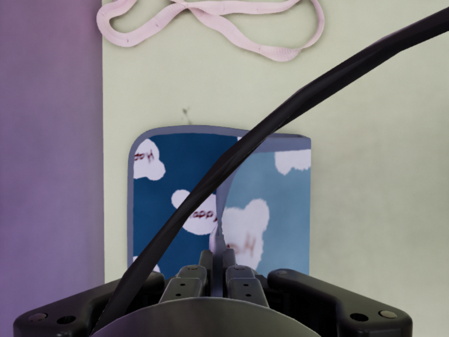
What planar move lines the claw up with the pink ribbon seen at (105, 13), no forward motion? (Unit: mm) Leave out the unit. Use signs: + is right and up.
[-135, 227]

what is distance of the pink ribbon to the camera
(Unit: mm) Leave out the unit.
403

